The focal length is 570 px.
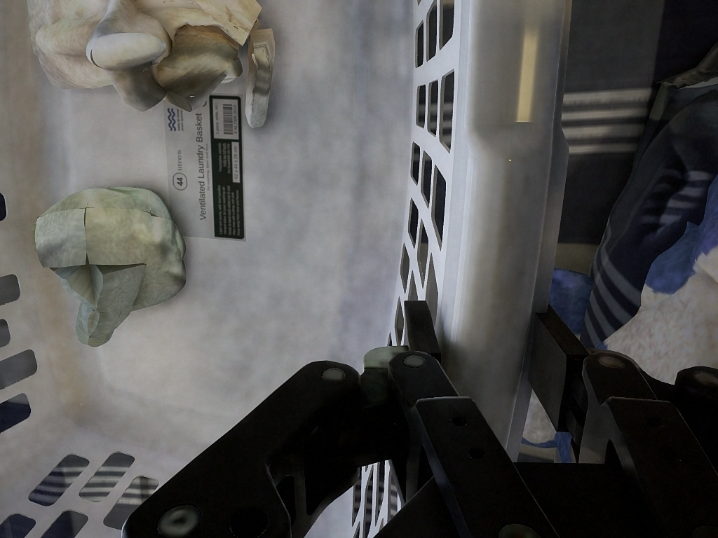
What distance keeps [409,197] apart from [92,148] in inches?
9.93

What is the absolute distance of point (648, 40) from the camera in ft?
1.163

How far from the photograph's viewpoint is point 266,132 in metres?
0.399

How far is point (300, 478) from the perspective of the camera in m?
0.107

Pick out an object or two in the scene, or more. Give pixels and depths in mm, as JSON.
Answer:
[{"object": "small pale green cloth", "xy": [121, 230], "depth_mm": 387}]

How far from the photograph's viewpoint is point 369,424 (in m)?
0.122

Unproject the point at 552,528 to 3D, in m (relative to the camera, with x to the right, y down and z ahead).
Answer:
(0.026, 0.035, 0.076)

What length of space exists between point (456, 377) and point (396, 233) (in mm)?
258

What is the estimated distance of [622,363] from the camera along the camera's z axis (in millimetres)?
127

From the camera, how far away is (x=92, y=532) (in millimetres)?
415

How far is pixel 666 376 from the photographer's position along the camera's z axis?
0.709 ft

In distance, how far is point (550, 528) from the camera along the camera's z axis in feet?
0.248

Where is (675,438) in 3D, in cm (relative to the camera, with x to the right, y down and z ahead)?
(5.3, 2.8, 9.4)

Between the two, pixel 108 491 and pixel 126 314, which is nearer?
pixel 126 314

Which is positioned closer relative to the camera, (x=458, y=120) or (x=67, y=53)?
(x=458, y=120)

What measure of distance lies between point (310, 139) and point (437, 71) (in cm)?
17.7

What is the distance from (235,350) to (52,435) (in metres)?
0.179

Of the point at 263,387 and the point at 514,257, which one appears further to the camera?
the point at 263,387
